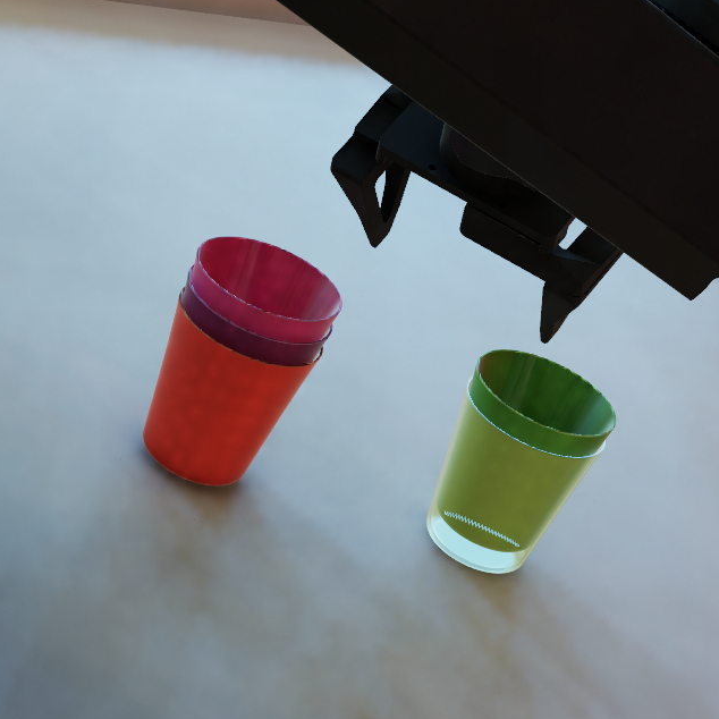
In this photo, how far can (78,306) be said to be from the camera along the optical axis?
226.6cm

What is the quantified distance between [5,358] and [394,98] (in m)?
0.250

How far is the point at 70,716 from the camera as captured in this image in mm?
1920

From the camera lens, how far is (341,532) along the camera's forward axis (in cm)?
216.7

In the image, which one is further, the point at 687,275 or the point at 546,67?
the point at 687,275

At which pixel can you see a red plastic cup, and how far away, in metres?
[218,398], 2.116 metres

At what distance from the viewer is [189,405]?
212.4 centimetres

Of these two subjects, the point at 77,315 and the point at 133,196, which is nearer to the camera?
the point at 77,315

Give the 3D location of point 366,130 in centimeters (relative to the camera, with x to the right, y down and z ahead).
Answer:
(0.4, -11.4, 210.2)

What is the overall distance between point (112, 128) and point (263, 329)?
1.351 ft

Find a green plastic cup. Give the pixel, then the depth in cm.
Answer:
(525,392), 220.8 cm

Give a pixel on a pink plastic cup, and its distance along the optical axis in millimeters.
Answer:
(276, 277), 2162 millimeters

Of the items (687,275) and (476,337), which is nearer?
(687,275)

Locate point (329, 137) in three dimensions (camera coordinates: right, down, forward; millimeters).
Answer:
(-18, -136, 2589)

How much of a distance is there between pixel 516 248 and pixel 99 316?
0.299 metres

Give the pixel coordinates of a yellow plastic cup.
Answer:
(483, 514)

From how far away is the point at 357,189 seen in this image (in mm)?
2098

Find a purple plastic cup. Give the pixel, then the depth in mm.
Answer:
(235, 336), 2097 mm

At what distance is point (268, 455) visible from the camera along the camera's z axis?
86.89 inches

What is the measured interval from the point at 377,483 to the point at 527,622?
12.2cm

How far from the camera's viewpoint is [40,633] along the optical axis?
77.55 inches

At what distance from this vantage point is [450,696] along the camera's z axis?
2.068m
